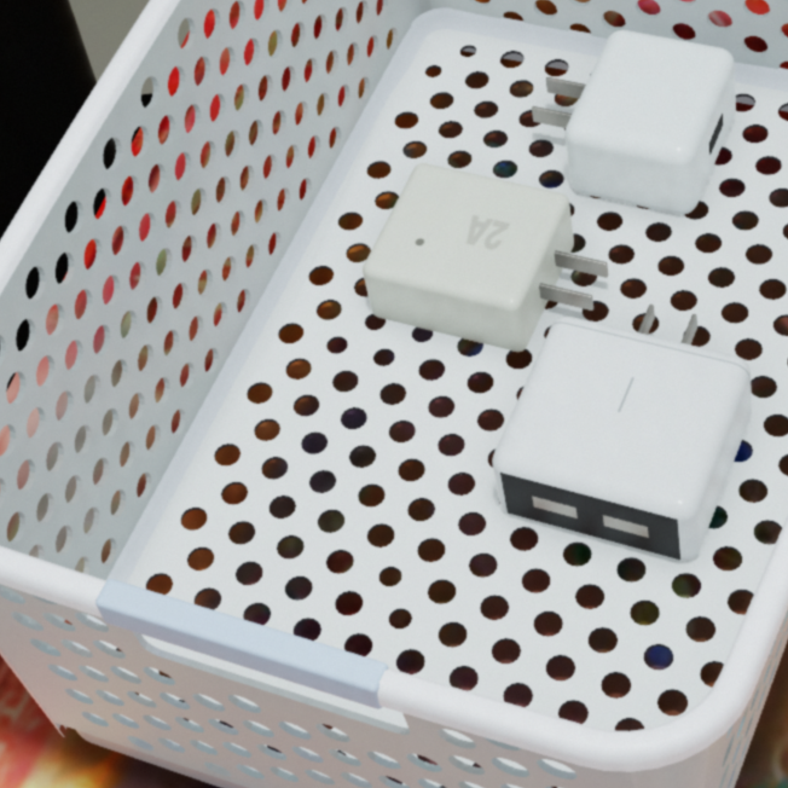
Input: Tell me the width of the large white charger seen at (659, 461) in the real world. (Unit: cm) Leave out the unit.
Output: 6.0
Input: Between the white charger seen at (658, 131) and the large white charger seen at (659, 461), what's the distance? (Unit: cm) Leave out the unit.
Output: 11.5
